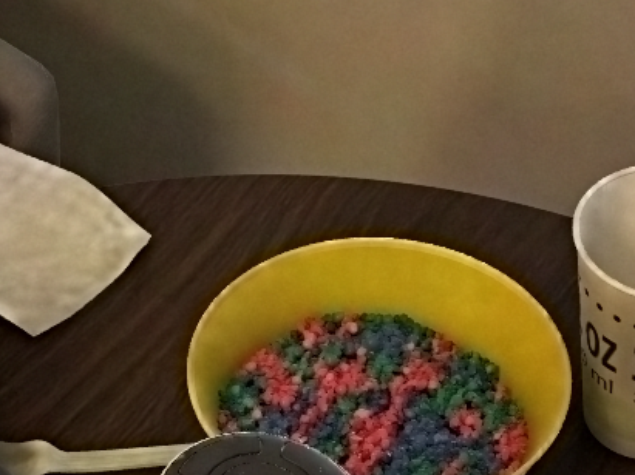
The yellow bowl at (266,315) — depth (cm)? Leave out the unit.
236
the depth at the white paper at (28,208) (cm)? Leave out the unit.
247
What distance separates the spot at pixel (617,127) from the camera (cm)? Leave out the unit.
306
